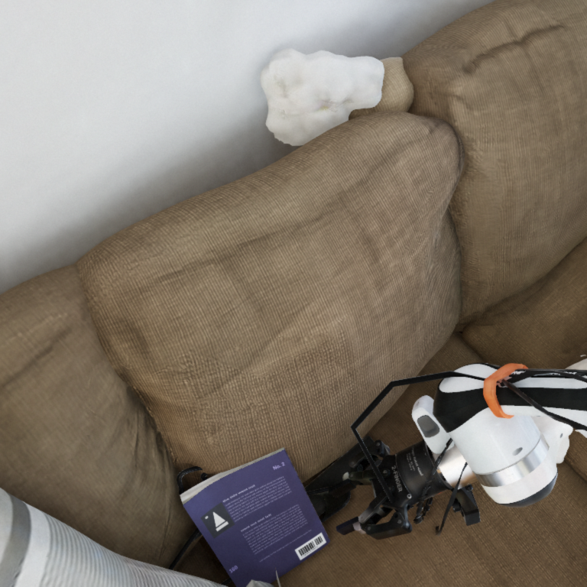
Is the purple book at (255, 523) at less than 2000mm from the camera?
yes
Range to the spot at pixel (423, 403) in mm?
around 1049mm
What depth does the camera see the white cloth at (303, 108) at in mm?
around 1054mm
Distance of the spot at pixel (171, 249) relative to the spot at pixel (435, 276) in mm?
around 411mm
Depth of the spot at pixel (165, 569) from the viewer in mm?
around 946mm
